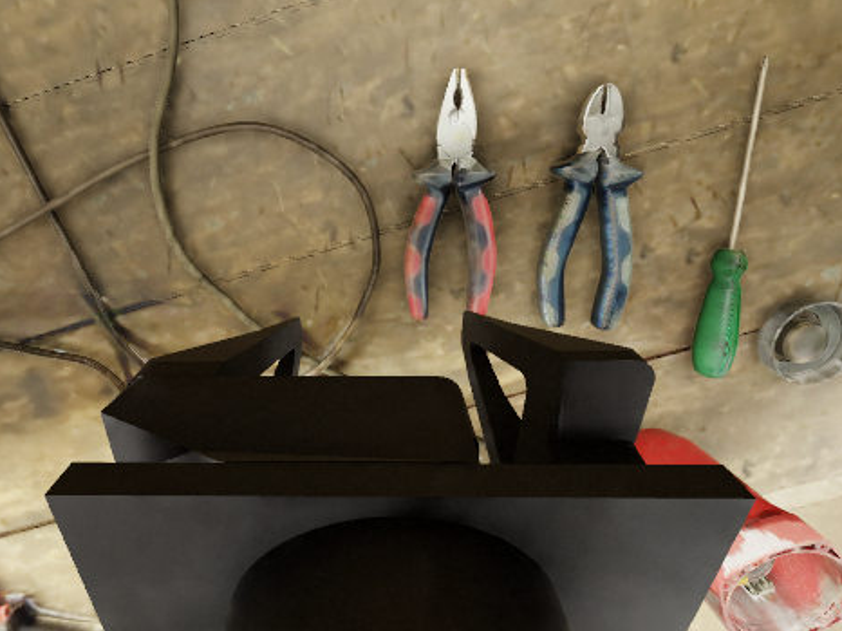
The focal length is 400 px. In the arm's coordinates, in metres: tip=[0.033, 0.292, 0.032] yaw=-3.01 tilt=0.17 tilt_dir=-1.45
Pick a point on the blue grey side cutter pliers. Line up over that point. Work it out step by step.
Blue grey side cutter pliers: at (608, 205)
Going straight down, the gripper lands at: (377, 267)
Offset right in the image ≈ 0.150 m
Offset up in the image ≈ 0.044 m
Image right, in the arm's axes = (cos(yaw), sin(yaw)) = (cos(-3.01), sin(-3.01)) = (-0.991, -0.131)
Image up, in the arm's axes = (-sin(yaw), cos(yaw)) = (0.131, -0.991)
Move = offset right × image right + offset up × image up = 0.150 × (-0.991, -0.131) + 0.044 × (0.131, -0.991) = (-0.143, -0.063) m
Target = tip + move = (0.033, 0.292) + (-0.143, -0.063) = (-0.110, 0.229) m
Length of the move = √((-0.143)² + (-0.063)²) = 0.156 m
Lined up before moving (within 0.02 m)? 0.156 ≥ 0.02, so no
